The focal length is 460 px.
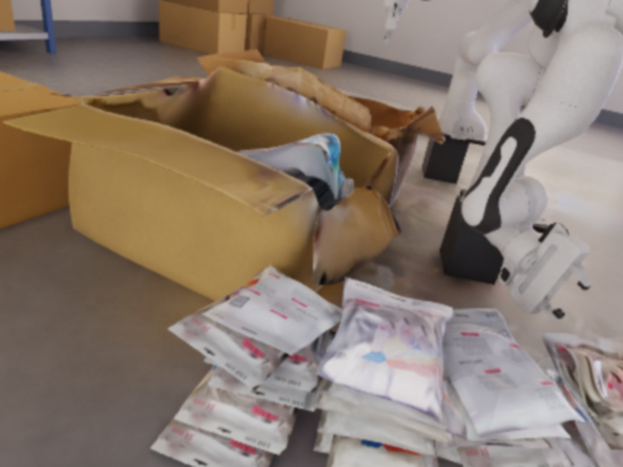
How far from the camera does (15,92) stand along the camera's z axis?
122.0 centimetres

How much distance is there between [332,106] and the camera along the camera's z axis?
1.276 meters

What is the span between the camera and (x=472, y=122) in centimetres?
180.5

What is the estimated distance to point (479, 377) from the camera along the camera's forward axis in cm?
68.7

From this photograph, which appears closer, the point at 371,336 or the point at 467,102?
the point at 371,336

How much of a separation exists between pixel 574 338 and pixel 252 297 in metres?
0.613

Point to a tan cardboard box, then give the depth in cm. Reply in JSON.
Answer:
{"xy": [259, 189], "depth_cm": 77.0}

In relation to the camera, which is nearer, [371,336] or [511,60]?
[371,336]

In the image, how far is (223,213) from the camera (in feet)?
3.128

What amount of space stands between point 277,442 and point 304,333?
0.549 feet

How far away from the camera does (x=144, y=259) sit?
3.596ft

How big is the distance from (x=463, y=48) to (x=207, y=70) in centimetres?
93.8

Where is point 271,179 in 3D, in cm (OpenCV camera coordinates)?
(-7.1, -9.6, 81.9)

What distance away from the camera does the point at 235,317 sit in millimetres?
695

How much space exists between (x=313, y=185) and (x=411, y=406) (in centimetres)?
58.8

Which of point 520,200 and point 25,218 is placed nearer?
point 520,200

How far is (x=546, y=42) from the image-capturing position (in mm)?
897

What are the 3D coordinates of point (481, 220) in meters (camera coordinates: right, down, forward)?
(0.342, -0.027, 0.914)
